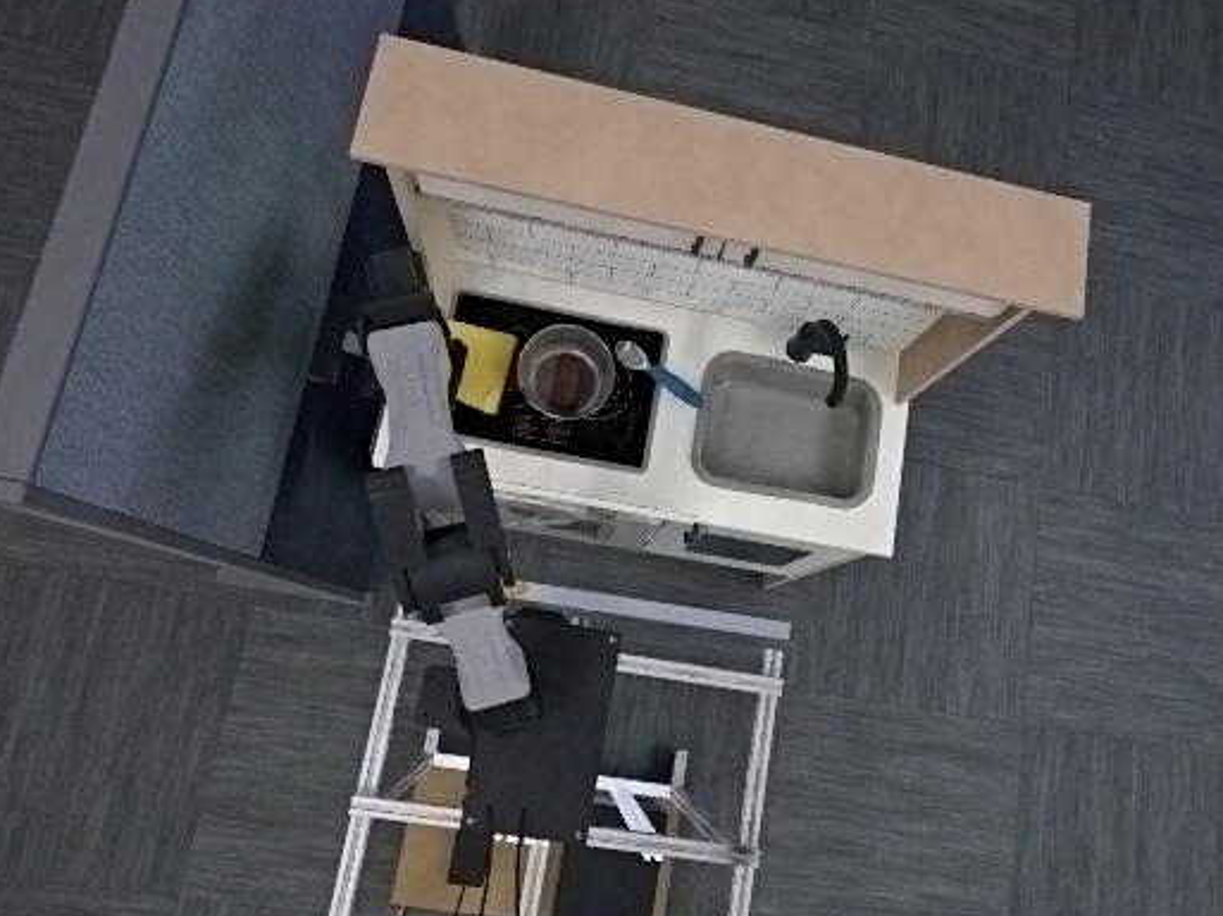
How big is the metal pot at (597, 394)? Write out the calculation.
Physical span ≈ 12.0 cm
Edges: (517, 372), (615, 372)
Span in pixels = 615 − 517 = 98 px
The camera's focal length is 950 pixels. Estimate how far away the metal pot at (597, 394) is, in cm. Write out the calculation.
Depth = focal length × physical span ÷ span in pixels = 950 × 12.0 ÷ 98 = 116.3 cm
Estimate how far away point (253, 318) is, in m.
1.083
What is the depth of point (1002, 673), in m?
1.930
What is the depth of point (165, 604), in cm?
168.8
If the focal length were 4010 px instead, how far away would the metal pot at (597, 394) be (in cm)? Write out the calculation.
Depth = focal length × physical span ÷ span in pixels = 4010 × 12.0 ÷ 98 = 491.0 cm
